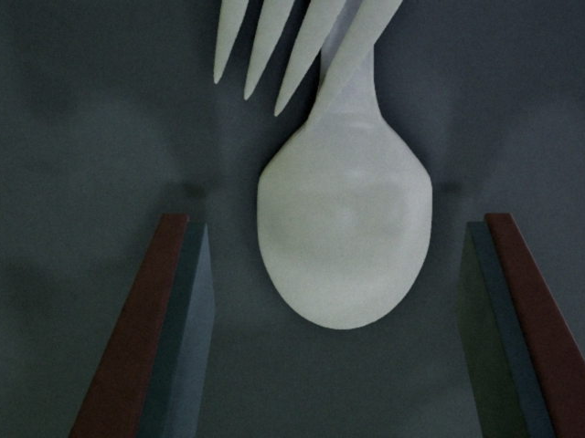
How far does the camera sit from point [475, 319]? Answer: 11.4 centimeters.
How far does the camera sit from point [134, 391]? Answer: 9.1 centimeters.
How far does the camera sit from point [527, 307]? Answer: 10.2 centimeters.
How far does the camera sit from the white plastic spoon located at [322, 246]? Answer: 13.9 centimeters.
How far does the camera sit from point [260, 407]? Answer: 18.8 centimeters.
